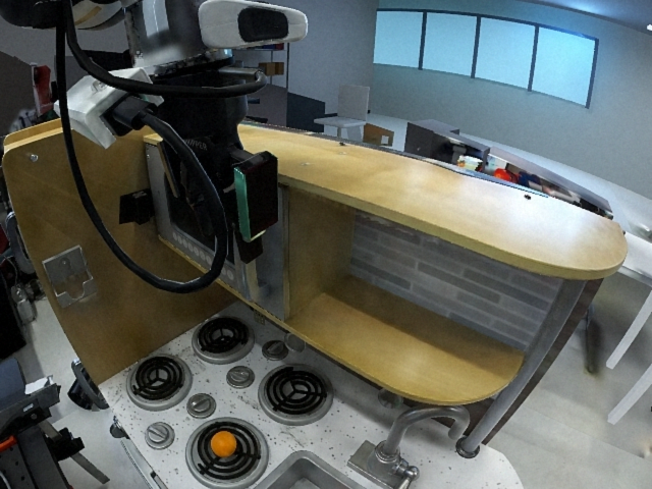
From the viewpoint of this photo, the faucet at (x=413, y=416) is 33.8 cm away.
From the viewpoint of this photo, the tap lever at (x=412, y=472) is 38.3 cm away.
From the viewpoint of this photo, the orange fruit at (x=225, y=438) is 41.7 cm away.
From the viewpoint of this photo, point (x=223, y=30) is 16.8 cm away.
